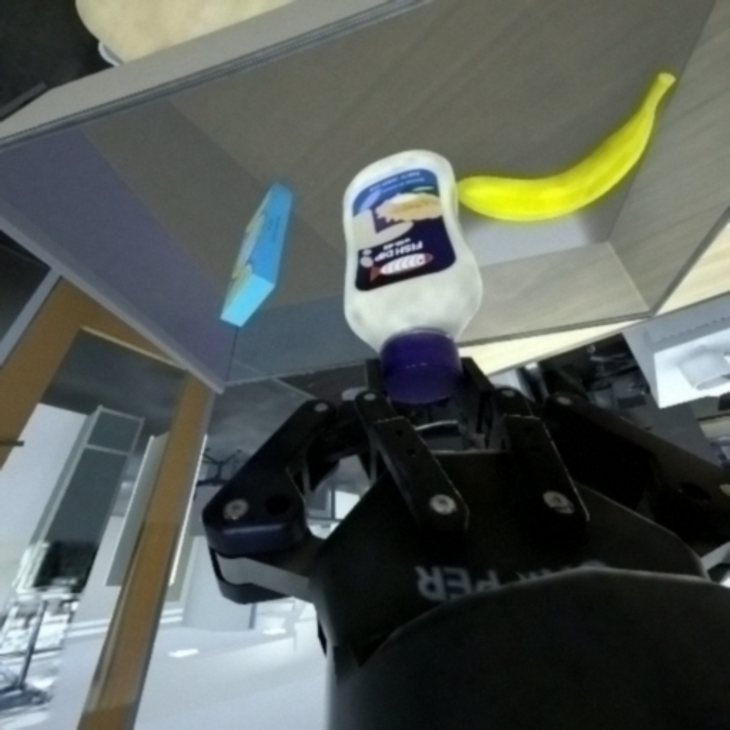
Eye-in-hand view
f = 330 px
How much distance lies between the yellow banana at pixel (565, 186) and point (702, 317), point to point? Use m. Tell me briefly. Best guess: 0.574 metres.
Which is more close to camera, point (542, 357) or point (119, 633)? Answer in a sentence. Point (542, 357) is nearer the lens.
What's the range from the camera to the blue box at pixel (261, 247)? Use m. Tell me briefly. 0.269 metres from the camera.
How far does the yellow banana at pixel (565, 186) lie from the point of view of this shot? Use m. Tell me briefly. About 0.304 metres.
